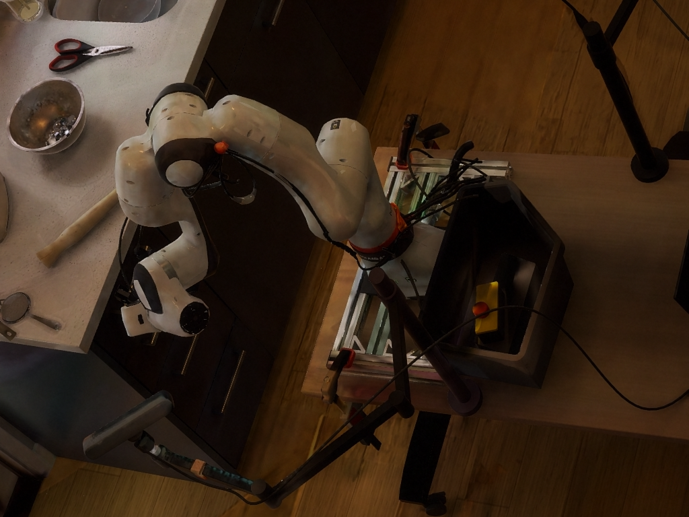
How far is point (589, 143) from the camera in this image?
431.1 centimetres

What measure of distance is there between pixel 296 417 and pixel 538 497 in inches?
27.75

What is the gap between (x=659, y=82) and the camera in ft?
14.189

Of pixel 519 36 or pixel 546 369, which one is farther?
pixel 519 36

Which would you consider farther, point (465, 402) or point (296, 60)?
point (296, 60)

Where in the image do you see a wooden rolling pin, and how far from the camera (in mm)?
[86, 221], 3533 mm

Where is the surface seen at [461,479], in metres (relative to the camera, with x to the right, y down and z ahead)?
(0.288, 0.542, 3.969)

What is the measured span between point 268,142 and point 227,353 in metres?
1.136

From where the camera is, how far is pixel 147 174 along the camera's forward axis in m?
2.993

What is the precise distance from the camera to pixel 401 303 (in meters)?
2.849

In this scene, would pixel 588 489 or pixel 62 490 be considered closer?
pixel 588 489

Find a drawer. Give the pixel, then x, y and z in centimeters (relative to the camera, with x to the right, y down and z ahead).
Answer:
(238,388), at (-26.6, 32.7, 406.5)

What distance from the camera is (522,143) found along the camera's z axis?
14.397ft

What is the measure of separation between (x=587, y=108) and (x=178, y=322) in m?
1.601

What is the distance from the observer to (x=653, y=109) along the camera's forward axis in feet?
14.077

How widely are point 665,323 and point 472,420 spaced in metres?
1.005

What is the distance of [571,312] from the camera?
3210 millimetres

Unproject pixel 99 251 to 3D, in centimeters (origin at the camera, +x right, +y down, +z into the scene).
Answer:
(-53.4, -1.5, 352.4)

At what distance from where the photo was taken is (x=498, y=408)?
10.389 feet
